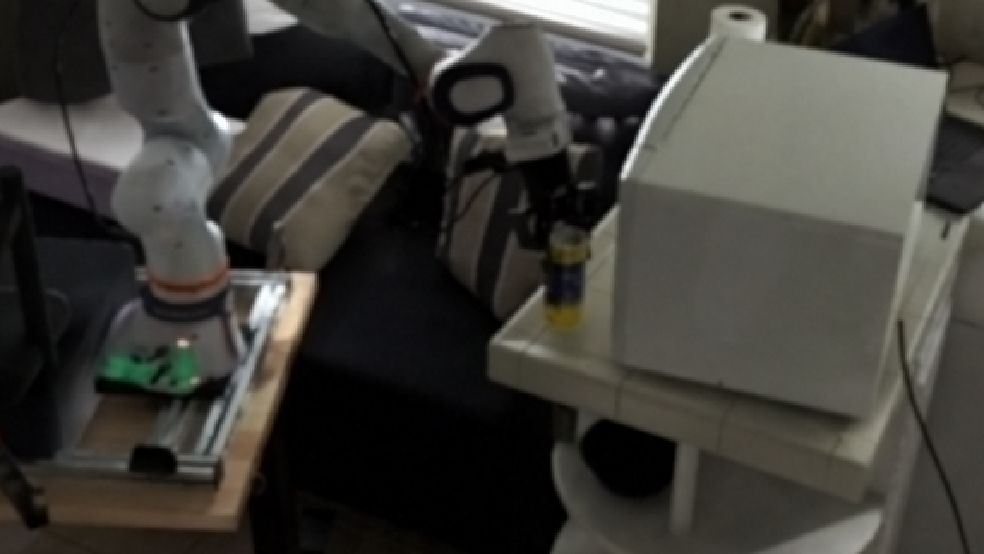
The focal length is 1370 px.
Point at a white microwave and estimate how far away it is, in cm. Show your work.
Position in the image: (815, 271)
Edge pixels: (618, 182), (913, 247)
Size in pixels = √((913 - 618)² + (247 - 182)²) = 302 px
Physical size ≈ 38.6 cm
Distance = focal length × physical size / size in pixels = 1370 × 38.6 / 302 = 175.1 cm
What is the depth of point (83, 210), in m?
3.120
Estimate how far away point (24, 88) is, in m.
3.150
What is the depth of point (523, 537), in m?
2.765
